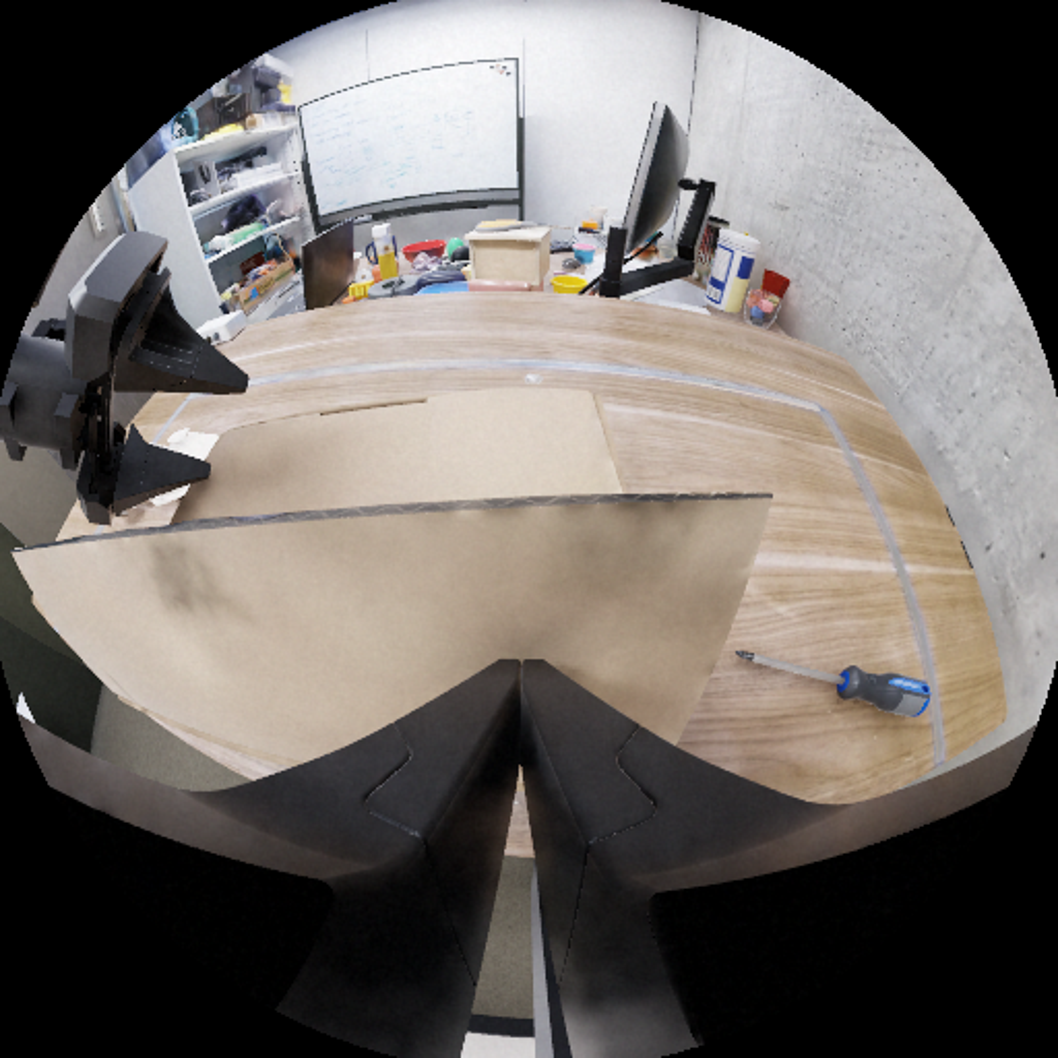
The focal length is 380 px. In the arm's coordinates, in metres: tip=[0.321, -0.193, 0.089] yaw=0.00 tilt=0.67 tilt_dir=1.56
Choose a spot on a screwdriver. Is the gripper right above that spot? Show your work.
Screwdriver: pixel (895, 695)
Going straight down, the gripper lands at: (521, 692)
Offset right in the image ≈ 0.287 m
Offset up in the image ≈ -0.026 m
Image right, in the arm's axes = (cos(yaw), sin(yaw)) = (cos(0.00), sin(0.00)) = (1.000, 0.000)
Image up, in the arm's axes = (-sin(yaw), cos(yaw)) = (0.000, 1.000)
Move = offset right × image right + offset up × image up = 0.287 × (1.000, 0.000) + (-0.026) × (0.000, 1.000) = (0.287, -0.026) m
Target = tip + move = (0.321, -0.193) + (0.287, -0.026) = (0.608, -0.219) m
Distance to move = √(0.287² + (-0.026)²) = 0.288 m
Lined up (within 0.02 m)? 0.288 ≥ 0.02, so no
